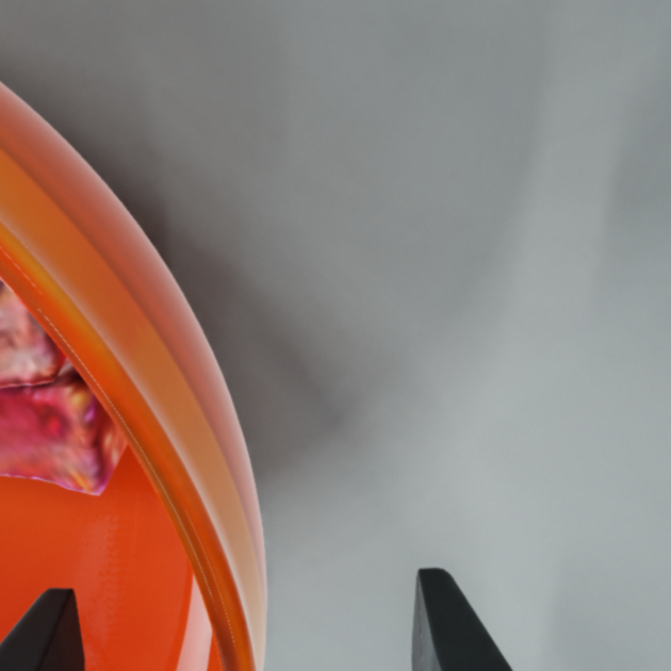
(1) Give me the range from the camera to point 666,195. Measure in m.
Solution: 0.148 m
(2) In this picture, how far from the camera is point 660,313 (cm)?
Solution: 15.6 cm
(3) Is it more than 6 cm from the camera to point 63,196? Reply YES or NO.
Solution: YES
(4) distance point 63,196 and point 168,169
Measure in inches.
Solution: 1.9 in
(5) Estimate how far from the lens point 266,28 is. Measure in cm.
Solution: 15.2 cm
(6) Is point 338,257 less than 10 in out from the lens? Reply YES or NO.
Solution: YES
